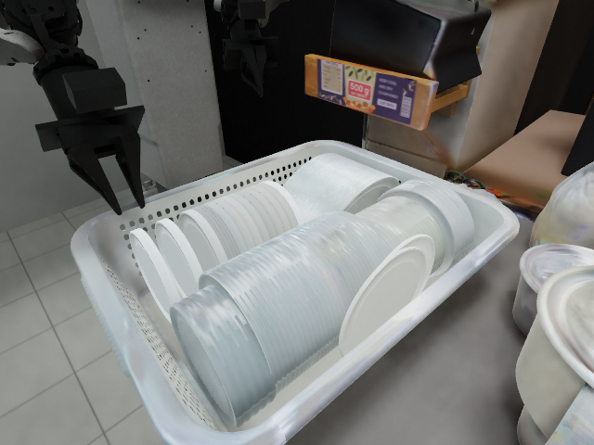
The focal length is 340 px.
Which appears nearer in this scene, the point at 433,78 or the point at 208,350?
the point at 208,350

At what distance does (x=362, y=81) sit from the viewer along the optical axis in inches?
20.33

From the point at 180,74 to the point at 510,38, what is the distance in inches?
25.35

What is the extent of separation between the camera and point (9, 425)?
1147mm

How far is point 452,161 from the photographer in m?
0.68

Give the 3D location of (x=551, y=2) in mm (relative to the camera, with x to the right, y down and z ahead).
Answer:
(517, -448, 698)

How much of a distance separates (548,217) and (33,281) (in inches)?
82.99

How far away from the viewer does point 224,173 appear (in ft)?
1.69

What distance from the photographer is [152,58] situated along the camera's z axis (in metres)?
0.69

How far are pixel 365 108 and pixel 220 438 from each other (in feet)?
1.55

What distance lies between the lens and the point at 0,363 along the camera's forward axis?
4.397 feet

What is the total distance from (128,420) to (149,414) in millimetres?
1174

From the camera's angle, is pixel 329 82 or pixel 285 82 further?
pixel 285 82

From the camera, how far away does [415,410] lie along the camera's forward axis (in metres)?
0.34

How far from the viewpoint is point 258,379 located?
273 millimetres

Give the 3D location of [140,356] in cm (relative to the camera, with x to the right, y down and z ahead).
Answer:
(-11.6, 10.0, 25.5)
